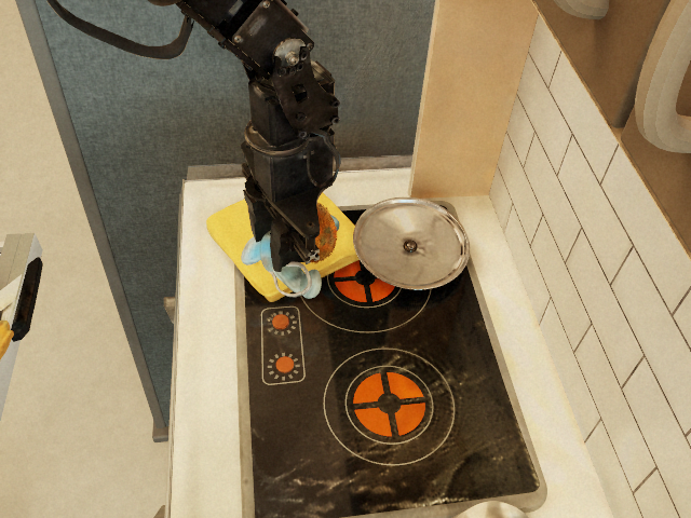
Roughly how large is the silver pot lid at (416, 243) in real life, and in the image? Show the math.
Actual size: about 9.6 cm
Endpoints: (353, 243), (469, 243)
Size in pixels = 469 - 353 = 116 px
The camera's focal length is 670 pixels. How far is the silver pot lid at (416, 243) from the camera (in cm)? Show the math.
Depth = focal length * actual size / size in pixels = 670 * 9.6 / 116 = 55.4 cm
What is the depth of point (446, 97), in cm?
52.7
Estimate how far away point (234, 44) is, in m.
0.334
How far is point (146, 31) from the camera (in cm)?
66.2
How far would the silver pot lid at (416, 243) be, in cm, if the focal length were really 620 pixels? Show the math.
Depth = focal length * actual size / size in pixels = 620 * 9.6 / 116 = 51.3 cm
